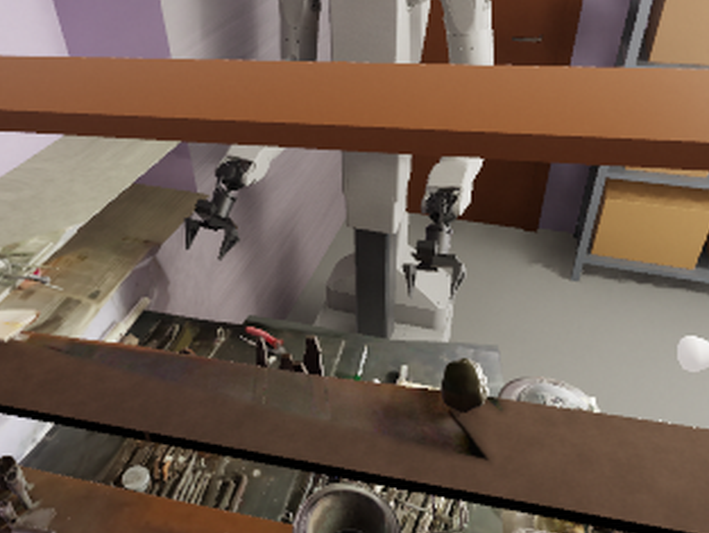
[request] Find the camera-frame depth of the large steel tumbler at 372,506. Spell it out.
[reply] Ninety-seven centimetres.
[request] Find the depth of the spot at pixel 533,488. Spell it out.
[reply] Sixty-seven centimetres.
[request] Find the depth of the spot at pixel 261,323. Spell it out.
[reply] One hundred sixty-one centimetres.
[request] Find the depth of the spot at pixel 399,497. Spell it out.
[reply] One hundred twenty centimetres.
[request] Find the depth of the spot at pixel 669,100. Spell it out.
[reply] Forty-five centimetres.
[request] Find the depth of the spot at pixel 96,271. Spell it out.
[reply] One hundred fifty-two centimetres.
